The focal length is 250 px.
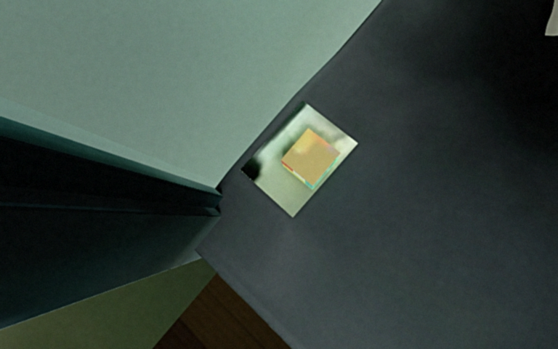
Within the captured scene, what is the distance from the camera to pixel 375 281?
41.9 cm

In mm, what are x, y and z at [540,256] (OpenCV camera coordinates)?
(409, 128, 398)

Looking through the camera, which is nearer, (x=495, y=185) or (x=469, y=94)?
(x=495, y=185)

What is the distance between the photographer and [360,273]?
1.391ft

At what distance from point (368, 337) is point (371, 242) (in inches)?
5.83

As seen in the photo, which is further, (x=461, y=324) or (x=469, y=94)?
(x=469, y=94)

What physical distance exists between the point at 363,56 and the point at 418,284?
417mm

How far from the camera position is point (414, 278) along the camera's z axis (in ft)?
1.354

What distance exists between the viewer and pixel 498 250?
406 mm

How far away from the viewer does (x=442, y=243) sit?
41.7 centimetres

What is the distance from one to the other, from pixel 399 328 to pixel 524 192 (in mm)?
302

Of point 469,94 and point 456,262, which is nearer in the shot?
point 456,262

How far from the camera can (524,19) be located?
1.528 feet

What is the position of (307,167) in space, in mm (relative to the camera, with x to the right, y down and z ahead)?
(44, -11, 392)

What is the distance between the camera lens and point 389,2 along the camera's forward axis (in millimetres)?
501

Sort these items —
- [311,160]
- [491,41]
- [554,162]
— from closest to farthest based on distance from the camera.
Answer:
[311,160], [554,162], [491,41]

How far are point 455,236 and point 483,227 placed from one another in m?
0.046

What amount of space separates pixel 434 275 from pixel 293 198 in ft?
0.843

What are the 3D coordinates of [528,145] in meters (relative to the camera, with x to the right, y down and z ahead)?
(0.420, -0.049, 0.428)

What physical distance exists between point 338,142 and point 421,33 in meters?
0.275

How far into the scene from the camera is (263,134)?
18.31 inches

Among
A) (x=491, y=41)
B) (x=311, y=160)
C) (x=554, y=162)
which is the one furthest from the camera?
(x=491, y=41)

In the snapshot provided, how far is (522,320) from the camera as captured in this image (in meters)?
0.386
